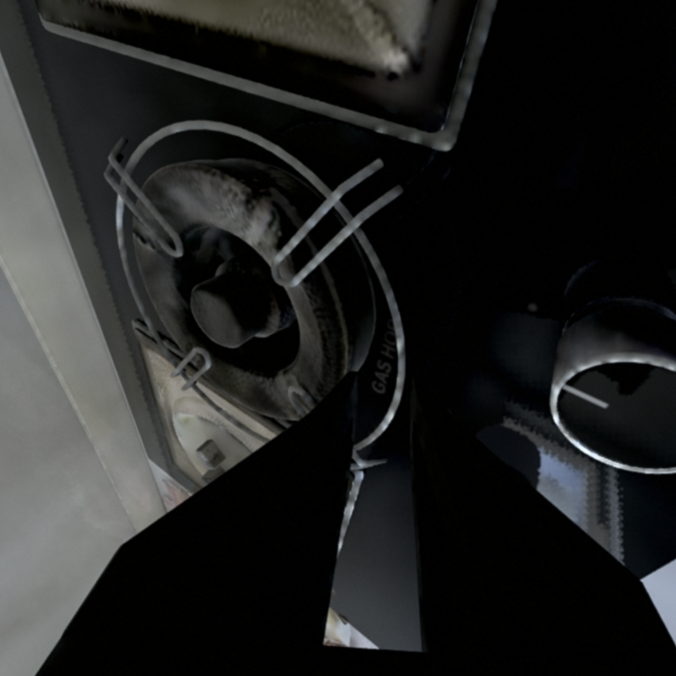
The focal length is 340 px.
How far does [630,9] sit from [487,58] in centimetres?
3.2

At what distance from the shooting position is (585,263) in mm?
94

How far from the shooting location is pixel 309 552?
9.1 cm

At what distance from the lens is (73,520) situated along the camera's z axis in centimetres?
54.1

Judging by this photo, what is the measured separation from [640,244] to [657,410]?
46 millimetres

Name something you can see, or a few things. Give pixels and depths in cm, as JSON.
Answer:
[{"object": "hob knob", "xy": [625, 414], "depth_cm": 7.9}]

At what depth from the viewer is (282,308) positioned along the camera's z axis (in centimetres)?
16.2

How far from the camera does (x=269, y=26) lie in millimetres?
108

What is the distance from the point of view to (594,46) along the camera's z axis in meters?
0.068

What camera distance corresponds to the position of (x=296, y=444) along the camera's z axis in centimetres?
7.0

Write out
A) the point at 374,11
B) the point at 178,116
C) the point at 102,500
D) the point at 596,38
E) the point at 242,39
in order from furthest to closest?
the point at 102,500 > the point at 178,116 > the point at 242,39 > the point at 374,11 > the point at 596,38

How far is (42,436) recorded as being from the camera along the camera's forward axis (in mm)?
439

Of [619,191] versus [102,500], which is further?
[102,500]

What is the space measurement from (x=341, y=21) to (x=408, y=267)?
0.272 ft

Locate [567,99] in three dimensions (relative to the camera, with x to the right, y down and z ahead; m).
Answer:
(0.061, -0.064, 0.076)

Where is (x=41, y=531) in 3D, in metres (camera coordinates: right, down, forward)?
(-0.350, 0.225, 0.508)

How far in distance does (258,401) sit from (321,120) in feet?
0.443

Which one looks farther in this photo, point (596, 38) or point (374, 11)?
point (374, 11)
